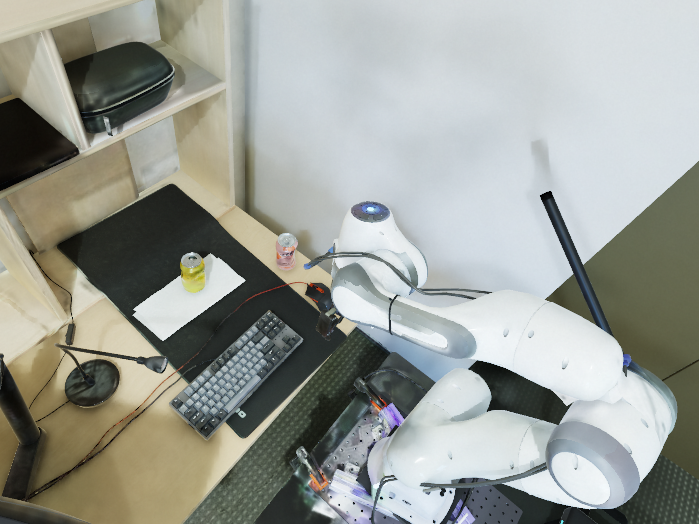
**Question:** Would you say the black gooseneck desk lamp located at (x=88, y=388) is behind the black desk mat located at (x=150, y=249), depth-wise, from the camera's view?
(1) No
(2) Yes
**Answer:** 1

**Question:** Checking: how far is the surface at (x=124, y=78) from my camera right now?
(1) 924.0 cm
(2) 434.6 cm
(3) 204.4 cm
(4) 96.2 cm
**Answer:** 4

**Question:** Check if the black zip case located at (x=144, y=82) is closer to camera than the surface at (x=401, y=170).
(1) Yes
(2) No
**Answer:** 1

**Question:** Measure the black zip case located at (x=144, y=82) to the yellow soda can located at (x=193, y=277), straight line.
(1) 51.9 cm
(2) 235.5 cm
(3) 110.6 cm
(4) 501.5 cm
**Answer:** 1

